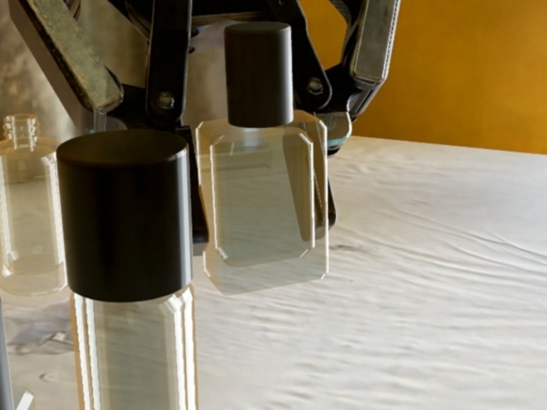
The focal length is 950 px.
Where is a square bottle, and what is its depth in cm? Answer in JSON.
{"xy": [279, 184], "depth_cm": 27.9}
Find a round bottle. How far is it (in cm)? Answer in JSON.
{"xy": [153, 356], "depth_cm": 23.4}
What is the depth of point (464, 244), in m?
0.418
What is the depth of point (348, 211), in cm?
46.2
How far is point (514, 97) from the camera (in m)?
0.612
